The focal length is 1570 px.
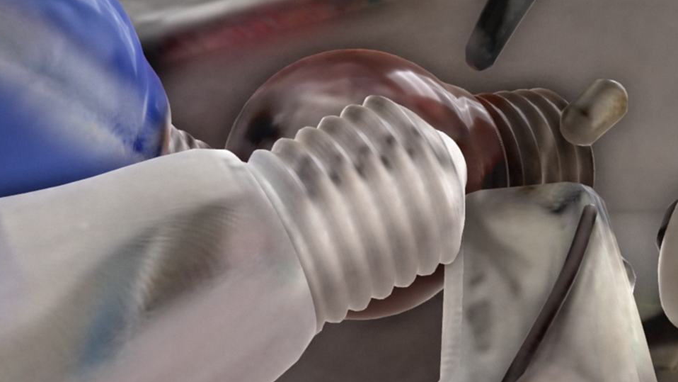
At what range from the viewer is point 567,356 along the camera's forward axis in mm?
218

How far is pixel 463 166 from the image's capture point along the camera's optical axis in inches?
8.94

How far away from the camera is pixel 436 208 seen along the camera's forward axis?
21.7 cm

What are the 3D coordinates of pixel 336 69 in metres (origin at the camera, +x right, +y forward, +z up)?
(0.000, 0.251, 0.019)

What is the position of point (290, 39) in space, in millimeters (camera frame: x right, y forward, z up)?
(-9, 281, 27)

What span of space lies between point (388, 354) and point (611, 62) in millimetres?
69

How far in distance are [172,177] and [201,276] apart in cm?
1.5

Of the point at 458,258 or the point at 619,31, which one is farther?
the point at 619,31

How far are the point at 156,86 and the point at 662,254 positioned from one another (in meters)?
0.084

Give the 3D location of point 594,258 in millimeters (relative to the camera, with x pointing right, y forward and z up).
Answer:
(38, 230, -10)

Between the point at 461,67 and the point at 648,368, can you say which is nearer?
the point at 648,368

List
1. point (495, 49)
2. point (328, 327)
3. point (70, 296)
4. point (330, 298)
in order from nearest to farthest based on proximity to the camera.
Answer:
point (70, 296), point (330, 298), point (495, 49), point (328, 327)

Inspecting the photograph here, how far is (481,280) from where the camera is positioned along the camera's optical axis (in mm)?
229

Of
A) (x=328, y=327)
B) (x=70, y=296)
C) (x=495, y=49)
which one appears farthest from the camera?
(x=328, y=327)

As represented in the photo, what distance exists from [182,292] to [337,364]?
77mm

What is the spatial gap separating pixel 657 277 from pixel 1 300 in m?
0.134

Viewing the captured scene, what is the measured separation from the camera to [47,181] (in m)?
0.222

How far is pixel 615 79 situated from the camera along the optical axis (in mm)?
291

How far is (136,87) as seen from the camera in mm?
231

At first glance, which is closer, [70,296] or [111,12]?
[70,296]

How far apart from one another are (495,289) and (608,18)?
0.081 m

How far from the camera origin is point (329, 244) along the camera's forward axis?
211 mm

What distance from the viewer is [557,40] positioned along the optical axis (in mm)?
290
